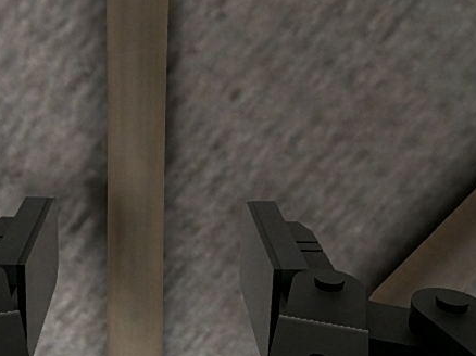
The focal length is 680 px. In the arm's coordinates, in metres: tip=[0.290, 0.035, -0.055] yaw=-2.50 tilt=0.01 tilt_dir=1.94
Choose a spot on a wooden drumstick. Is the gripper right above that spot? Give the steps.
Wooden drumstick: at (133, 131)
Where the gripper would land: (149, 220)
Error right in the image ≈ -0.004 m
Error up in the image ≈ 0.023 m
Image right, in the arm's axes = (cos(yaw), sin(yaw)) = (cos(-2.50), sin(-2.50)) = (-0.801, -0.598)
Image up, in the arm's axes = (-sin(yaw), cos(yaw)) = (0.598, -0.801)
Move = error right × image right + error up × image up = -0.004 × (-0.801, -0.598) + 0.023 × (0.598, -0.801) = (0.017, -0.016) m
Goal = tip + move = (0.290, 0.035) + (0.017, -0.016) = (0.307, 0.019) m
Length of the move = √(0.017² + (-0.016)²) = 0.023 m
Lined up (within 0.02 m)? 0.023 ≥ 0.02, so no
